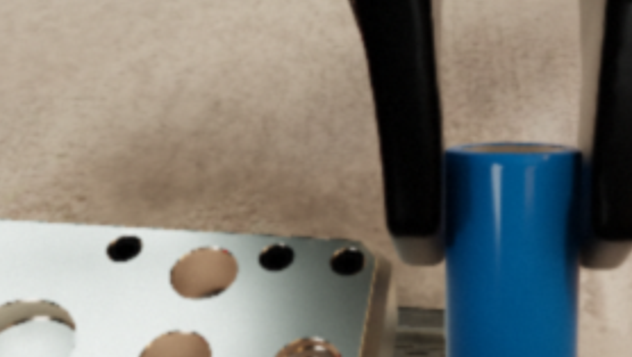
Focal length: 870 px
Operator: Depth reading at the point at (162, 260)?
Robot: The range from the camera to the point at (162, 260) is 10.6 inches.
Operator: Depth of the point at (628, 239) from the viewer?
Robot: In camera coordinates, the point at (628, 239) has a depth of 3.9 inches.
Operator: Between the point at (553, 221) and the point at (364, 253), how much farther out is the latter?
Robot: Seen from the camera, the point at (364, 253) lies further off than the point at (553, 221) by about 6.1 inches.
